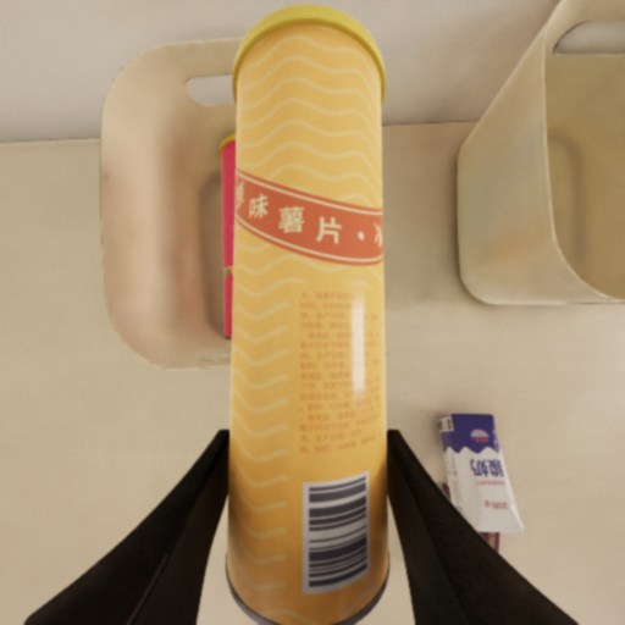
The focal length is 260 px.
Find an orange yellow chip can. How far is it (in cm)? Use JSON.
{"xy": [317, 574], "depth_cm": 8.1}
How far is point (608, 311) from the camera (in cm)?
32.5
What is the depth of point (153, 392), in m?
0.324
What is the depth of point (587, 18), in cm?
21.8
